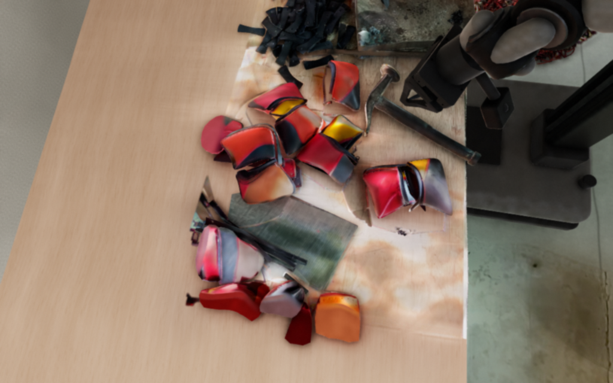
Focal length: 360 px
The camera is separated from the dark red block at (297,331) by 591 mm.
The multicoloured pouch at (393,181) is at a depth of 603 mm.
A straight line from the dark red block at (297,331) to the multicoloured pouch at (393,181) would be 292 mm long.
The spot at (538,103) is farther from the camera than the long black strips at (245,236) by 578 mm.
In this image, the depth of the spot at (273,307) is roughly 593 mm.
